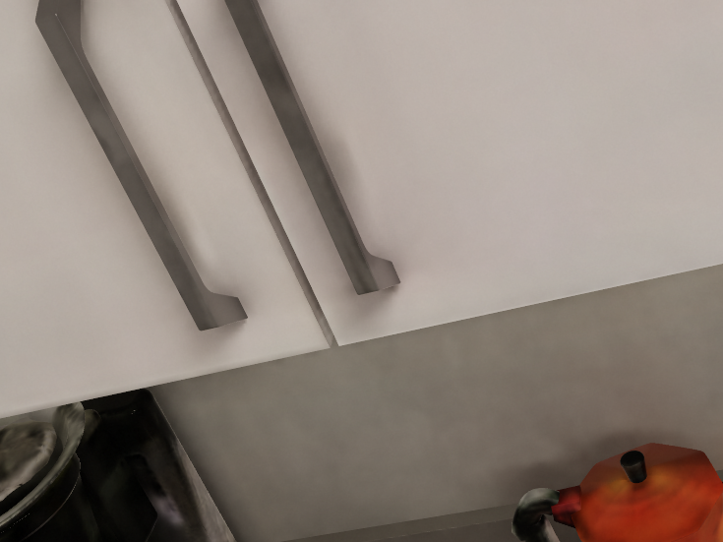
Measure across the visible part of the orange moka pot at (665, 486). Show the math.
Real size: about 14.4 cm
Opposite edges: (517, 504), (722, 504)
Apparent size = 722 - 517 = 205 px
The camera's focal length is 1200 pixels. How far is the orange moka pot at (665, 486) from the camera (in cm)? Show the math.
Depth = focal length * real size / apparent size = 1200 * 14.4 / 205 = 84.3 cm
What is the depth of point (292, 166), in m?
0.546
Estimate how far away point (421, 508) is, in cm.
108.4
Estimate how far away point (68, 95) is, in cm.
54.3
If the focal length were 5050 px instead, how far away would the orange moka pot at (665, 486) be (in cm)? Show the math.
Depth = focal length * real size / apparent size = 5050 * 14.4 / 205 = 354.7 cm
